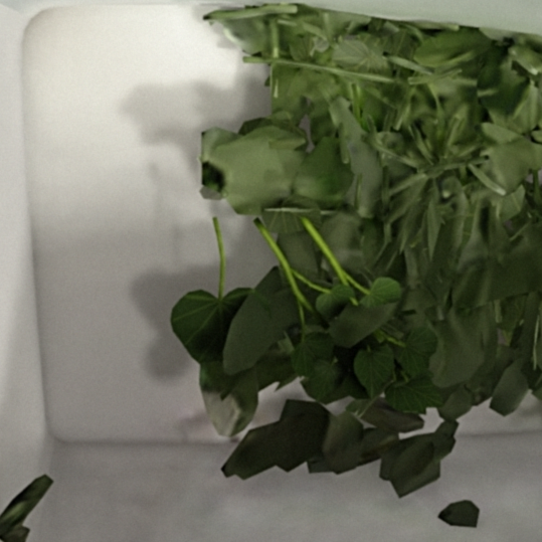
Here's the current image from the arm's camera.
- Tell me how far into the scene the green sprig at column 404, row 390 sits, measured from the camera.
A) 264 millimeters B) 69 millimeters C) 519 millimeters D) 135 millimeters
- C
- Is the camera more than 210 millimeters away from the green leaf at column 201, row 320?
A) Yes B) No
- A
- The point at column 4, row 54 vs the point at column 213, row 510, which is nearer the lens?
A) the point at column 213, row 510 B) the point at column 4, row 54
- B
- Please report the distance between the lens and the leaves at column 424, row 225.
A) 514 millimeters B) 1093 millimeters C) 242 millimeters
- A
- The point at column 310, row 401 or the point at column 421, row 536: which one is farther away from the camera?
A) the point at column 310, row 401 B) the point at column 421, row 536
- A
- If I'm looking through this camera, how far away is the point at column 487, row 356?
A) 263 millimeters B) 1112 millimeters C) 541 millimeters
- C
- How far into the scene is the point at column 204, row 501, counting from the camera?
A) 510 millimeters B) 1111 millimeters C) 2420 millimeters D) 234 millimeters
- A
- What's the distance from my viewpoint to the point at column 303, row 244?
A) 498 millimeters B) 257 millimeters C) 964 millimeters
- A
